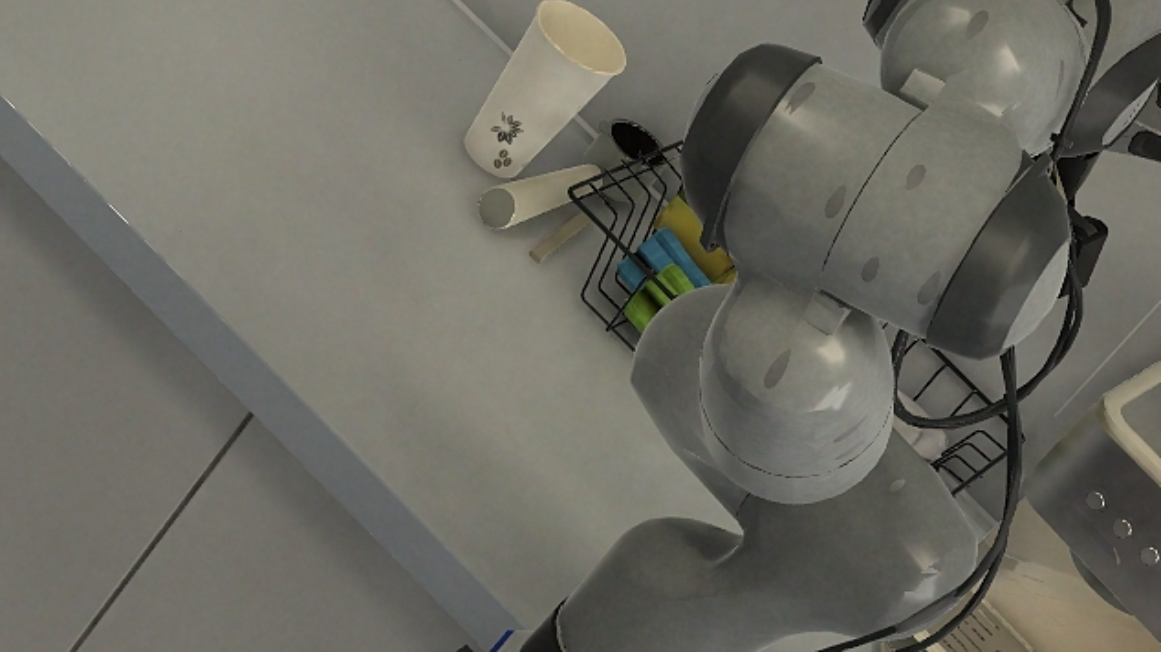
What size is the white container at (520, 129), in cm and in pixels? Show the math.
Real size ≈ 14.9 cm
Opposite edges: (467, 148), (598, 19)
Size in the image = √((598 - 467)² + (148 - 19)²) = 184 px
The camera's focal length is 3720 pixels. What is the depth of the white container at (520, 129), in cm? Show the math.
Distance from the camera = focal length · real size / size in the image = 3720 · 14.9 / 184 = 301.2 cm
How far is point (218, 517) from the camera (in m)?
2.752
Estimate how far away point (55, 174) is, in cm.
270.7
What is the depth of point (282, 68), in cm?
295.2
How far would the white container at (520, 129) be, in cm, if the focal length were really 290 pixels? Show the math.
Distance from the camera = focal length · real size / size in the image = 290 · 14.9 / 184 = 23.5 cm
